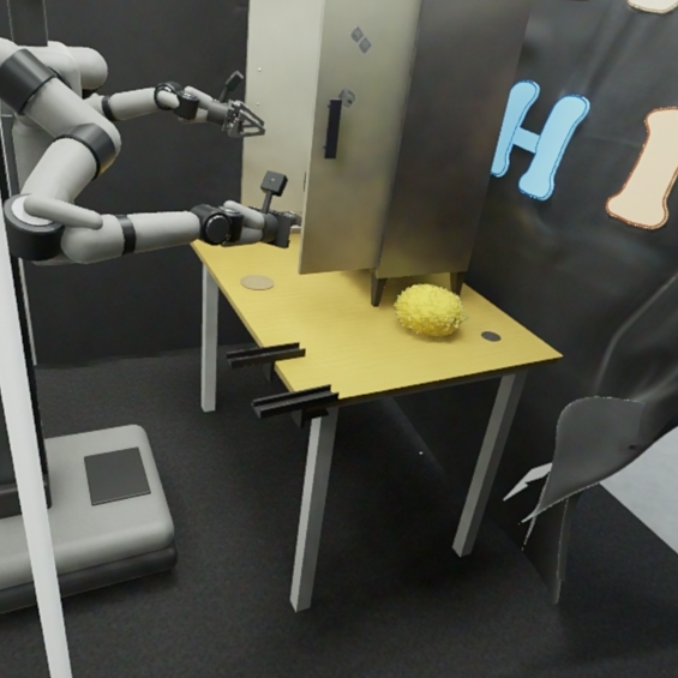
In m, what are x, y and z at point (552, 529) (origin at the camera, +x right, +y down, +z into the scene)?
(0.618, 0.551, 1.809)

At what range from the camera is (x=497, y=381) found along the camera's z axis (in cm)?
196.2

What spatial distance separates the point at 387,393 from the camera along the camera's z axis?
135.2cm

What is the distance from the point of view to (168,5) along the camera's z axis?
2050mm

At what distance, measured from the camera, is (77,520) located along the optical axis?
1.605m

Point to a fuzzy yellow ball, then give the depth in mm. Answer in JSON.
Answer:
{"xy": [419, 315], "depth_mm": 1513}

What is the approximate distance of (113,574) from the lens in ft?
5.254

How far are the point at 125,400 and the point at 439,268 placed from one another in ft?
4.446

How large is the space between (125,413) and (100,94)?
1100 mm

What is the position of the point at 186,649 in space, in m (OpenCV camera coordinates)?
(-0.373, 0.763, 1.556)

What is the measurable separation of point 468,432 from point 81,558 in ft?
3.995

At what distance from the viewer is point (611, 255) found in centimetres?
160.5

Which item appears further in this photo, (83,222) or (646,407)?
(646,407)

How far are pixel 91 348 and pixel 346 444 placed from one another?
1.082 m

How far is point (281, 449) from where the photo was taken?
2.247 metres

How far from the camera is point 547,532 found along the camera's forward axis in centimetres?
183.4

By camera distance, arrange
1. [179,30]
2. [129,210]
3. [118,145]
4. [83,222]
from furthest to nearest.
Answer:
1. [129,210]
2. [179,30]
3. [118,145]
4. [83,222]

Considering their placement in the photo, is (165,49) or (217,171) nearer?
(165,49)
